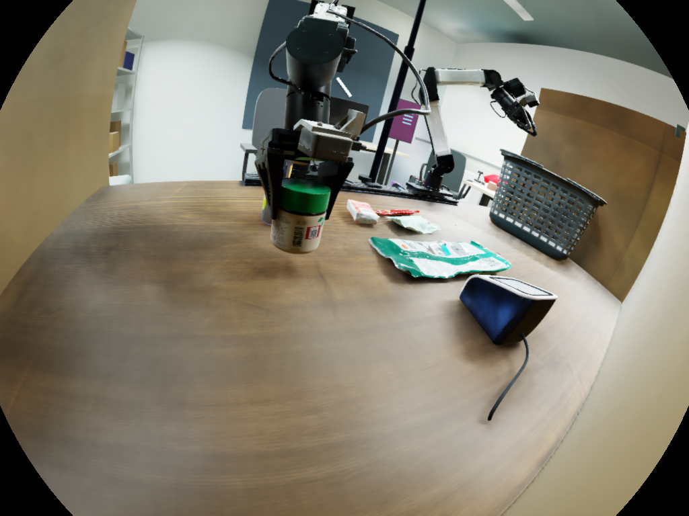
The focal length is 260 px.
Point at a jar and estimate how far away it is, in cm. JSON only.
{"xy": [291, 238], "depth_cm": 30.5}
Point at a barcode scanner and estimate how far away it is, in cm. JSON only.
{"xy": [525, 304], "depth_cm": 24.8}
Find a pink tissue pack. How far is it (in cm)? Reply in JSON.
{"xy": [358, 214], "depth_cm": 52.3}
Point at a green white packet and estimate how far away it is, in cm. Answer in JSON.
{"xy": [418, 263], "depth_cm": 41.1}
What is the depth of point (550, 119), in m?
0.851
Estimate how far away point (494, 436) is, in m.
0.177
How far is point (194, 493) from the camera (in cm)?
9.9
